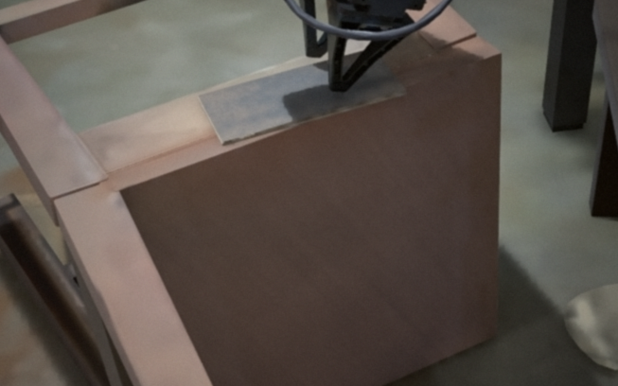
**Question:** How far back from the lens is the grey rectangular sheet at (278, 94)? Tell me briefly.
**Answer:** Estimated at 100.8 cm.

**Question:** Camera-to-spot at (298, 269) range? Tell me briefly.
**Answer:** Its depth is about 108.0 cm.

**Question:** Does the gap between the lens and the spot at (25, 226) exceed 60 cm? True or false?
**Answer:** true

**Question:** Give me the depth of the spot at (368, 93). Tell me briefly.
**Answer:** Estimated at 100.3 cm.

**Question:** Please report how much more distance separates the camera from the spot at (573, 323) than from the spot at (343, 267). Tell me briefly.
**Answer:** Just about 17.4 cm.

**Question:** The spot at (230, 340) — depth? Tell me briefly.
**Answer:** About 109.3 cm from the camera.

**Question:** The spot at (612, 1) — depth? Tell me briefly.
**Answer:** 126.5 cm from the camera.

